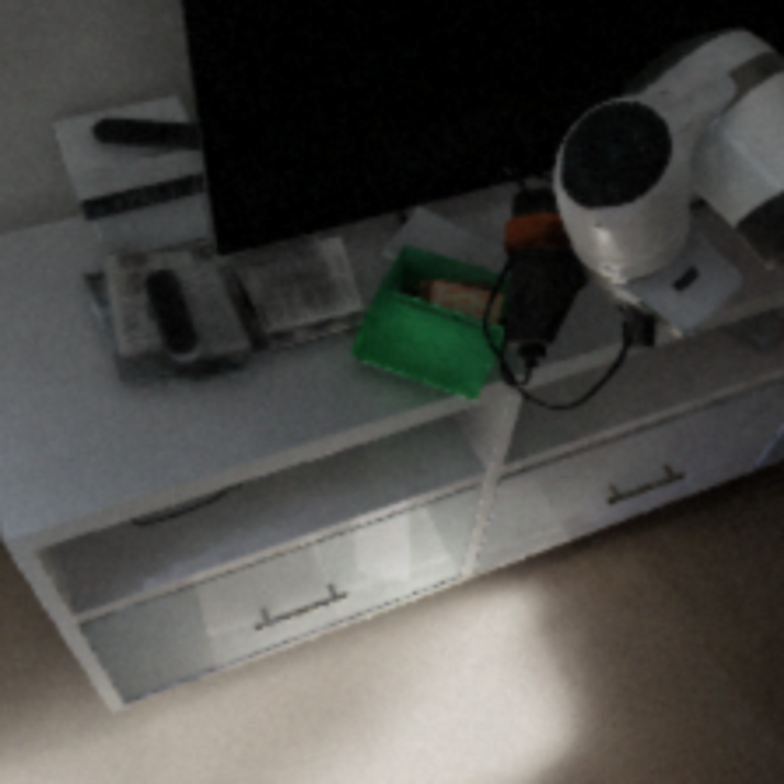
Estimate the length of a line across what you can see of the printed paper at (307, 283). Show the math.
Real size ≈ 12.3 cm
Edge pixels: (252, 297), (352, 272)
Apparent size = √((352 - 252)² + (297 - 272)²) = 103 px
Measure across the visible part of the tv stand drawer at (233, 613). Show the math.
Real size ≈ 52.6 cm
Edge pixels: (101, 663), (472, 524)
Apparent size = √((472 - 101)² + (663 - 524)²) = 396 px
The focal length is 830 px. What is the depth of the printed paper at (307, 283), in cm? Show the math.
Depth = focal length · real size / apparent size = 830 · 12.3 / 103 = 99.1 cm
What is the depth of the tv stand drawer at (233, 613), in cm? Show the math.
Depth = focal length · real size / apparent size = 830 · 52.6 / 396 = 110.2 cm
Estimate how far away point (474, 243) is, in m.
1.02
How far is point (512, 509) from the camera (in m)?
1.17
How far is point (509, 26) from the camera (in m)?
0.89
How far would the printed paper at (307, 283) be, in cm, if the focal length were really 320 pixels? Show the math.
Depth = focal length · real size / apparent size = 320 · 12.3 / 103 = 38.2 cm
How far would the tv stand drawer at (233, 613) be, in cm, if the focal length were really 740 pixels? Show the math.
Depth = focal length · real size / apparent size = 740 · 52.6 / 396 = 98.3 cm
